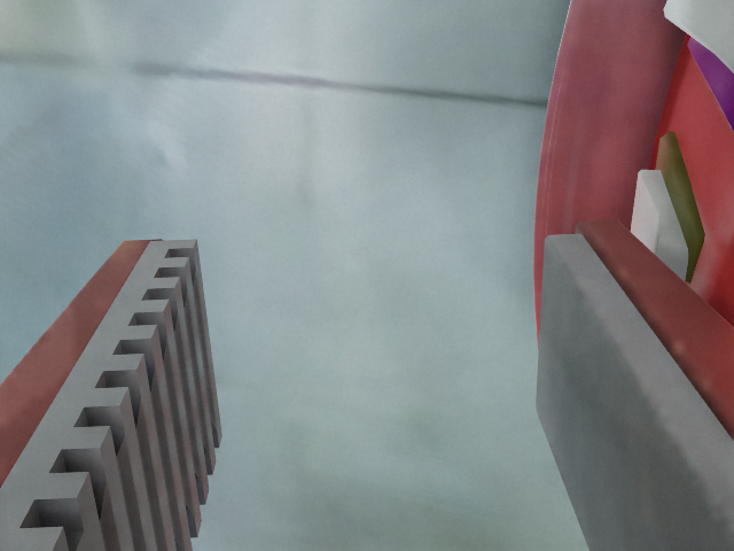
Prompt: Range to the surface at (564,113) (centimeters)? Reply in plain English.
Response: The estimated depth of the surface at (564,113) from the camera is 8.9 cm.

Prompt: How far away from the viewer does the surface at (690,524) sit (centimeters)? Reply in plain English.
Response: The z-distance from the camera to the surface at (690,524) is 4.1 cm.

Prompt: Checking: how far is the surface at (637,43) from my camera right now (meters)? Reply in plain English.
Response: The surface at (637,43) is at a depth of 0.085 m.

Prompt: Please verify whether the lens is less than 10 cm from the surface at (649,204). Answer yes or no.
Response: yes

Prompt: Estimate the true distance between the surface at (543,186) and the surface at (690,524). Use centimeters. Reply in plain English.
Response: The distance of the surface at (543,186) from the surface at (690,524) is about 5.7 cm.

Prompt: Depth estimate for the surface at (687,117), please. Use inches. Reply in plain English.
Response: The surface at (687,117) is at a depth of 3.0 in.

